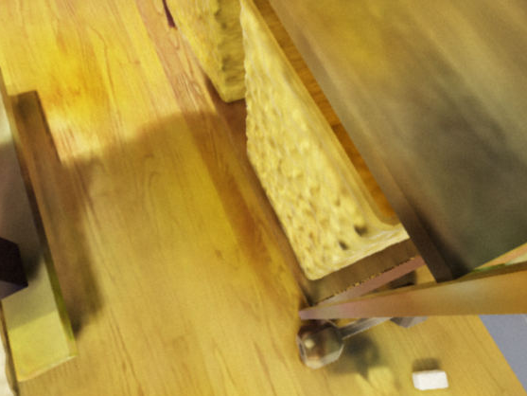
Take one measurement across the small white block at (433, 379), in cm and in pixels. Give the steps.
True size ~ 6.0 cm
Opposite edges: (413, 381), (446, 378)
Size in pixels = sqrt((446 - 413)**2 + (381 - 378)**2) = 33 px
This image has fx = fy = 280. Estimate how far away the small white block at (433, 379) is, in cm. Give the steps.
Distance = focal length * true size / size in pixels = 280 * 6.0 / 33 = 50.9 cm
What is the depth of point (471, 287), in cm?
12.9
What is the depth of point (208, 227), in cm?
61.5
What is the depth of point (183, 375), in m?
0.517
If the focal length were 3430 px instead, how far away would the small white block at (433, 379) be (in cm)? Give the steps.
Distance = focal length * true size / size in pixels = 3430 * 6.0 / 33 = 623.6 cm
